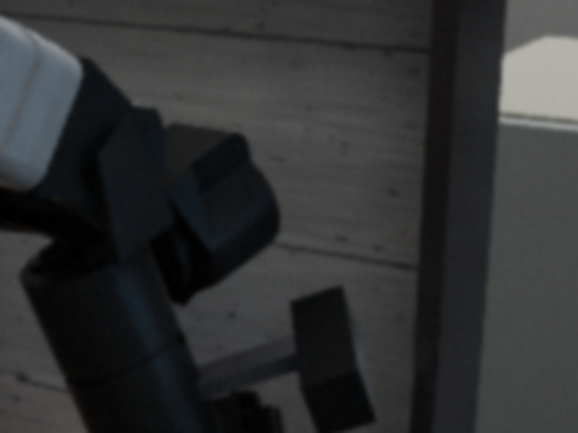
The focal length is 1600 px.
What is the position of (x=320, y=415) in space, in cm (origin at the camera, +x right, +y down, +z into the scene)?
(1.3, 8.2, 66.7)

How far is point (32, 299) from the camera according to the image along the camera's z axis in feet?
2.211

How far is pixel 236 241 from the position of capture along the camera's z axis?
0.715 metres

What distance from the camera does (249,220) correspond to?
0.720m

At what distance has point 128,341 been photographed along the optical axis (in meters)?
0.672

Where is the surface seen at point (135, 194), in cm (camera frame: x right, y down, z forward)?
(-6.1, -0.9, 64.0)

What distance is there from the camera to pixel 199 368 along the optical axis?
0.714m

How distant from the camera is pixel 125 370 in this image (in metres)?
0.676

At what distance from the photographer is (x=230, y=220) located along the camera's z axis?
0.713 m

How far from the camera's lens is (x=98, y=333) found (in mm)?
668

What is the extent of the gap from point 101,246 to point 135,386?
70mm

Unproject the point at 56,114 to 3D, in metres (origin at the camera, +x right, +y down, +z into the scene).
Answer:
(-0.088, -0.039, 0.606)

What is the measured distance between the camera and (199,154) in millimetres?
703
